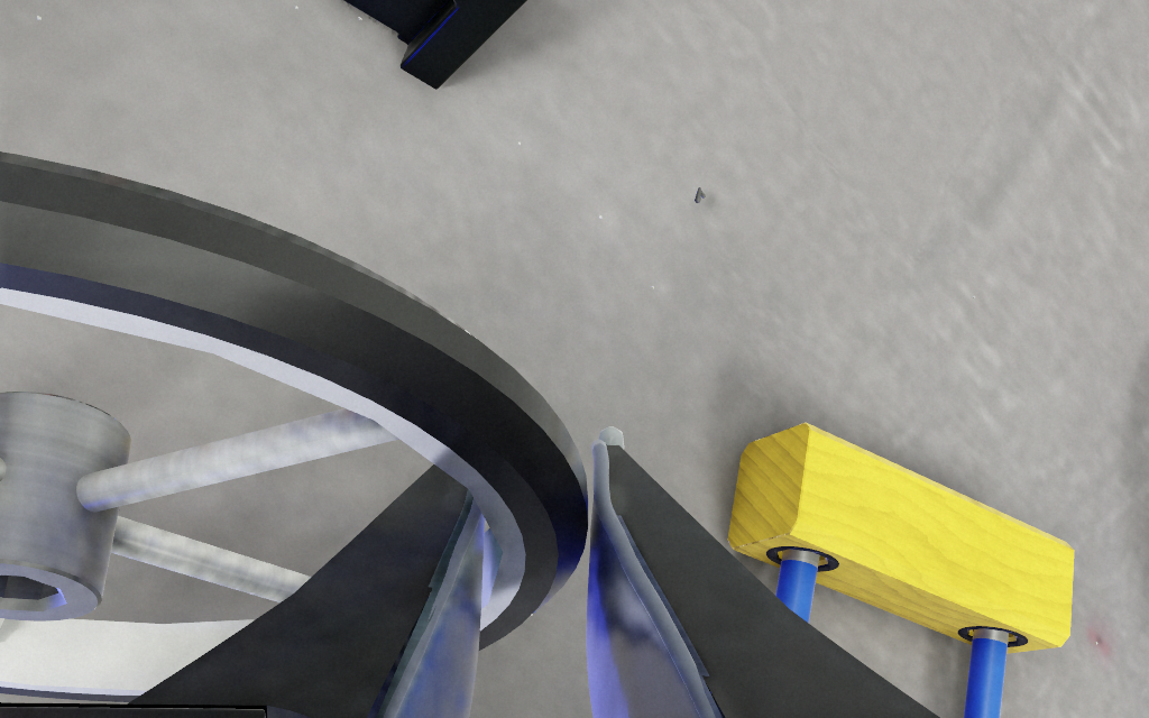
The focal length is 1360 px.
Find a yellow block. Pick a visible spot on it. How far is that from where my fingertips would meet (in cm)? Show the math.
Where the fingertips would meet: at (538, 488), depth: about 13.5 cm
Yellow block: at (882, 534), depth: about 29.6 cm
Forward = object depth - fingertip depth = 29.6 - 13.5 = 16.1 cm
Right of the fingertips: about 7.1 cm
Down from the fingertips: about 2.5 cm
Straight-line distance = sqrt(forward^2 + right^2 + down^2) = sqrt(16.1^2 + 7.1^2 + 2.5^2) = 17.8 cm
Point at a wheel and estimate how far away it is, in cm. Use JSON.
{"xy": [463, 394], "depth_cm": 9.8}
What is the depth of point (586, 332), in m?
0.302
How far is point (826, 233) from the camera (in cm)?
34.9
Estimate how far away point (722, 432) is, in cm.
31.3
